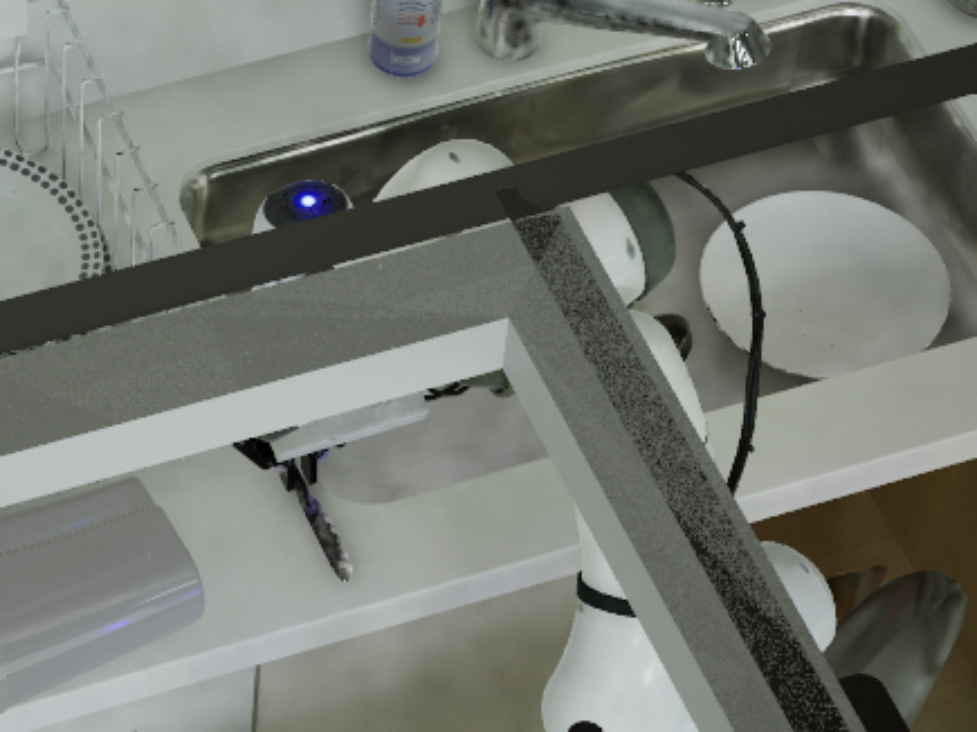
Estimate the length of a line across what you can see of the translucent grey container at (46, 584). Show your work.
Real size ≈ 15.0 cm
Edges: (21, 509), (96, 667)
Apparent size = √((96 - 21)² + (667 - 509)²) = 175 px
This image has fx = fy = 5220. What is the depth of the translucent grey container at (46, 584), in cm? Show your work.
Distance = focal length × real size / apparent size = 5220 × 15.0 / 175 = 447.4 cm
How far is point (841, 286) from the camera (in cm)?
487.1
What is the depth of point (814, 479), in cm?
454.0
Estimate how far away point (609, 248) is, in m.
3.83
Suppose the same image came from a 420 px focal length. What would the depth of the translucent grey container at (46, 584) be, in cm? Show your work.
Distance = focal length × real size / apparent size = 420 × 15.0 / 175 = 36.0 cm
